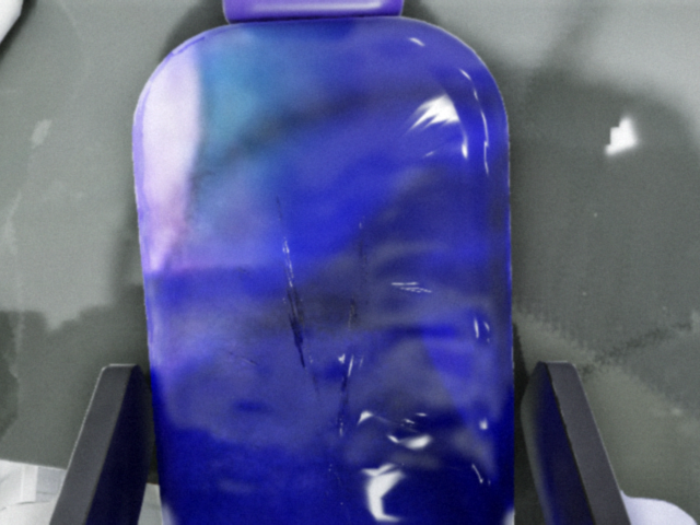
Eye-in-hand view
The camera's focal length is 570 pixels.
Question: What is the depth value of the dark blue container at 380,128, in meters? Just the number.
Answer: 0.100

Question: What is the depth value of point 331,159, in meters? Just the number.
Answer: 0.101

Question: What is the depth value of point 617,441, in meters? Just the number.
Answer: 0.139

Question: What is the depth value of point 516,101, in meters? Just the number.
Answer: 0.131

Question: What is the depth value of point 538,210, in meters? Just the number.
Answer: 0.134

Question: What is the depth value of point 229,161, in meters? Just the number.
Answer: 0.101

